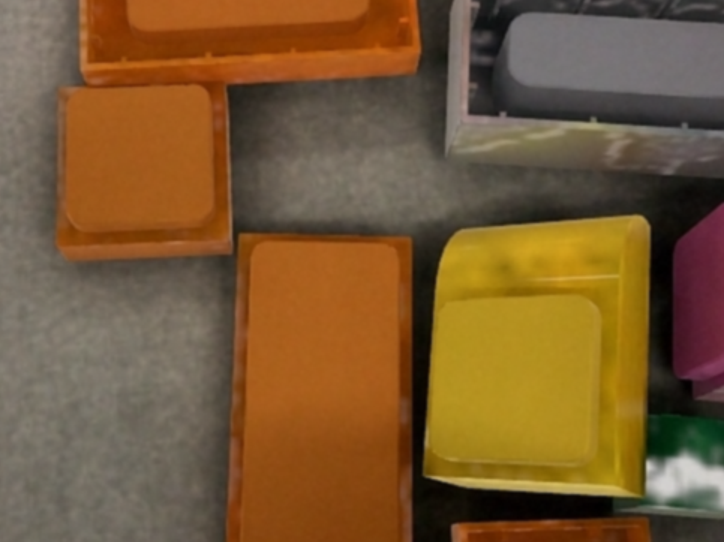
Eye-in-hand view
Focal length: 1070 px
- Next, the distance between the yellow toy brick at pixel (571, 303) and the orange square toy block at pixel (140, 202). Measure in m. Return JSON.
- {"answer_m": 0.078}
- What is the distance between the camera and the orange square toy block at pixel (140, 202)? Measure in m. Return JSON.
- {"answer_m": 0.190}
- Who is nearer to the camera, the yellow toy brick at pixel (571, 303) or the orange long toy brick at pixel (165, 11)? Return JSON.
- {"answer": "yellow toy brick"}
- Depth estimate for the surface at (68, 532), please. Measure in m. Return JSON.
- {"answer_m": 0.189}
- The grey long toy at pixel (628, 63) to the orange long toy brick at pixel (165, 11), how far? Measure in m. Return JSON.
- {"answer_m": 0.086}
